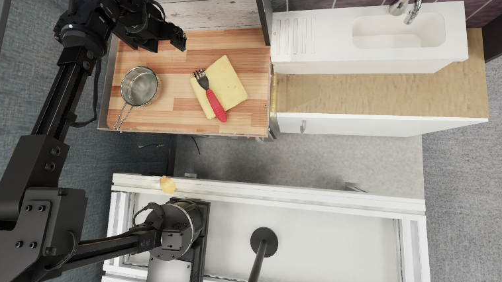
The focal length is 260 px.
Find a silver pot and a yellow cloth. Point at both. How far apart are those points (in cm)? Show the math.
Silver pot: pixel (133, 89), depth ≈ 65.3 cm
Yellow cloth: pixel (224, 73), depth ≈ 59.9 cm
Offset across the image ≈ 23.1 cm
Depth offset = 65.3 - 59.9 = 5.4 cm
Straight-line distance = √(offset across the image² + depth offset²) = √(23.1² + 5.4²) = 23.7 cm
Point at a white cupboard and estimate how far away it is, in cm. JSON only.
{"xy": [377, 127], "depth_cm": 76.6}
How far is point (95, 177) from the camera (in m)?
0.712
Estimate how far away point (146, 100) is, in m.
0.640
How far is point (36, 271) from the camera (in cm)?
20.7
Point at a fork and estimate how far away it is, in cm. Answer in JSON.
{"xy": [222, 113], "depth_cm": 57.3}
